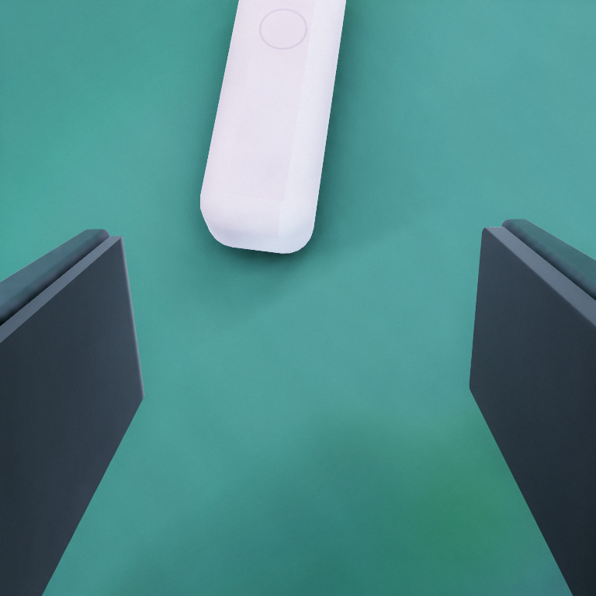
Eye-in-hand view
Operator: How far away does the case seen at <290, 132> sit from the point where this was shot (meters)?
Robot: Somewhere near 0.153 m.
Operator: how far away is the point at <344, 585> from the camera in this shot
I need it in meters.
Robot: About 0.149 m from the camera.
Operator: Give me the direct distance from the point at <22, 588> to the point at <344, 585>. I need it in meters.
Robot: About 0.107 m apart.
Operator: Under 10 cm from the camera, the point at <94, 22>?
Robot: no
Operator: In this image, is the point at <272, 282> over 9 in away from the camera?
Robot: no
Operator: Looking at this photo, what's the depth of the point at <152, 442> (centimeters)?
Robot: Depth: 15.8 cm.
